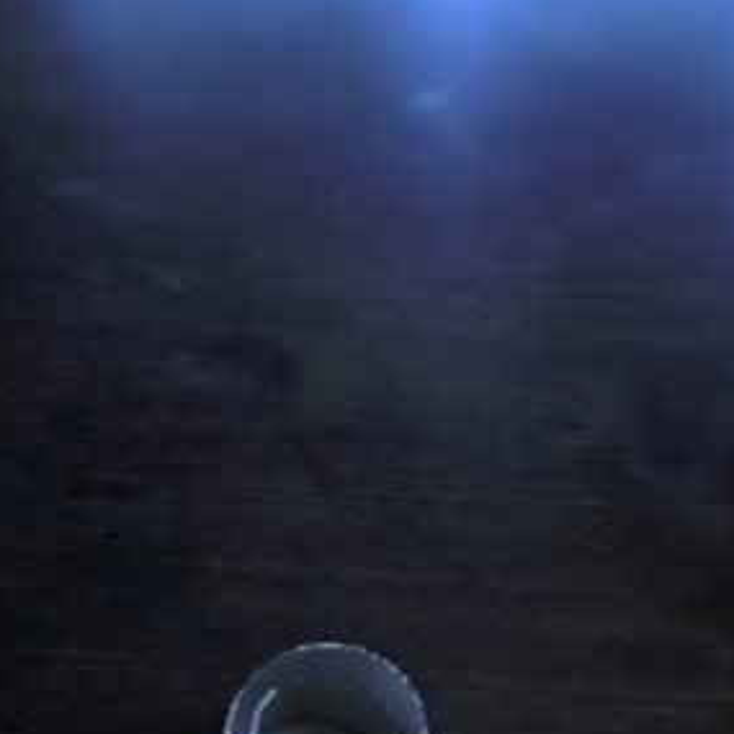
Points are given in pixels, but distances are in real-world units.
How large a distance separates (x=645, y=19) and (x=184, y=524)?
0.418 meters

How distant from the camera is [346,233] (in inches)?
36.06

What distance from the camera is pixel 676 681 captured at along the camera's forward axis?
2.473 ft

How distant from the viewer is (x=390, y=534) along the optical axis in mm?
805

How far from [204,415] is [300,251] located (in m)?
0.116

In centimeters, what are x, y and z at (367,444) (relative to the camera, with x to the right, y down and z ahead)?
(0.0, 3.9, 83.6)

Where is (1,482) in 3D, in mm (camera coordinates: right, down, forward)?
(-186, 59, 831)

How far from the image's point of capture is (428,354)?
866 millimetres

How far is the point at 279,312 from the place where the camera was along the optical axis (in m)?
0.886

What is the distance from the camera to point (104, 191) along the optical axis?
37.08 inches

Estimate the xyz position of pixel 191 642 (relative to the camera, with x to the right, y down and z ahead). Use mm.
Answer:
(-83, 131, 775)

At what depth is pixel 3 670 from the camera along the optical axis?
2.525 feet

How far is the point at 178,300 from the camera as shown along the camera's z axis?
0.895 metres

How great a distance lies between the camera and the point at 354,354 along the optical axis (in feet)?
2.849
